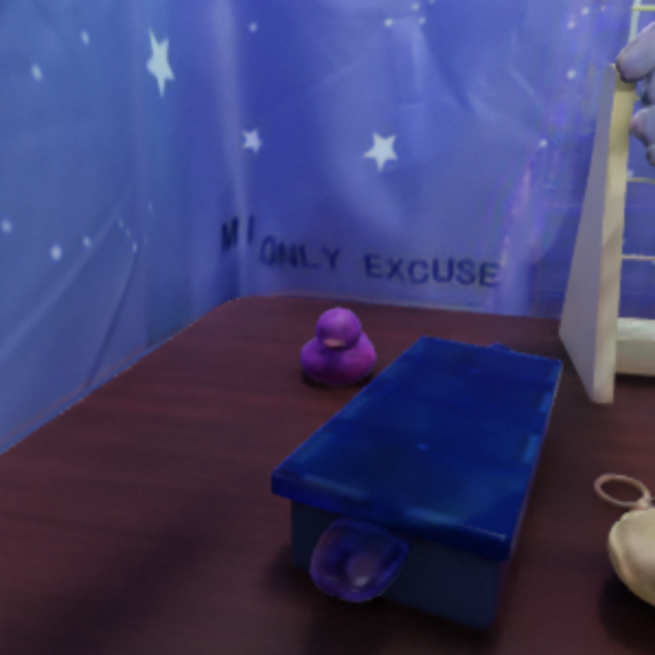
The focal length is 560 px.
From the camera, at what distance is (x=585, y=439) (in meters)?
0.281

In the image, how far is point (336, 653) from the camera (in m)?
0.171

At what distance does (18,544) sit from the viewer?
0.722 ft

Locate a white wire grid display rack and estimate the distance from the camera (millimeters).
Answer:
(599, 253), 320 millimeters

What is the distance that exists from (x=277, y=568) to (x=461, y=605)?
65 mm

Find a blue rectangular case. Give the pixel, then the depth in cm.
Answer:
(364,493), 17.6 cm

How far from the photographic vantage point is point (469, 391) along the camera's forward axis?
24.4 cm

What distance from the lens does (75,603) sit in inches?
7.61

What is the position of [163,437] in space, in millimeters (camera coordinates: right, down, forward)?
(-77, 52, 290)

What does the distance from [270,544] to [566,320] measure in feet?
0.948

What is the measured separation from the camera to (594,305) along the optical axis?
32.5cm

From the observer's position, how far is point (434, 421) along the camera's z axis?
218 millimetres

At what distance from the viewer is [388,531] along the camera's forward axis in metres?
0.176

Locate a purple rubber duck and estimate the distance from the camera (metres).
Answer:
(340, 355), 0.337 metres

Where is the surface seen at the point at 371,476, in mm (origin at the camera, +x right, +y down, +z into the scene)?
(16, 48, 185)

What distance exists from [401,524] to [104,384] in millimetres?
235
